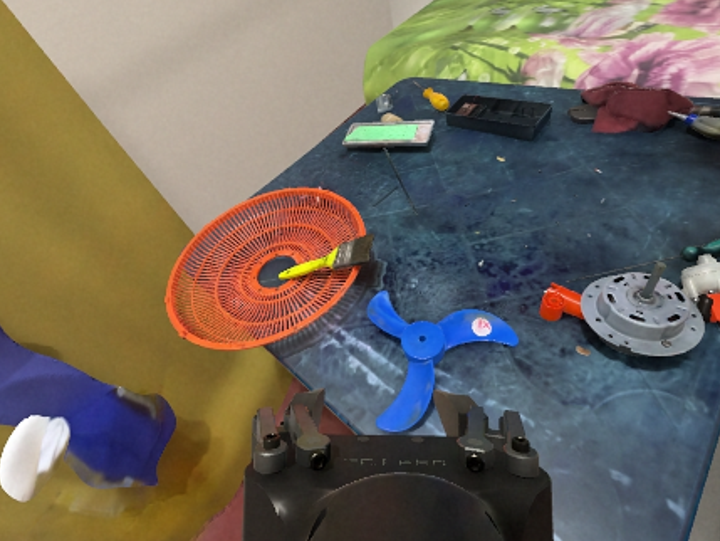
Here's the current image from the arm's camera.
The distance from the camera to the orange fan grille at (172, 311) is 19.6 inches.
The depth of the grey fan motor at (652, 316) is 12.6 inches.
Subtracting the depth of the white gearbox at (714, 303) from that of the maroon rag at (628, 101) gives 8.1 inches.
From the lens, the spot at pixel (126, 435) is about 26.1 inches away.
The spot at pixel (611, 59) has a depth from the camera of 38.5 inches.
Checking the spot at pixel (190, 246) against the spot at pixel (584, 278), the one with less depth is the spot at pixel (584, 278).
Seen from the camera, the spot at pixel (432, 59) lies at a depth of 52.2 inches.
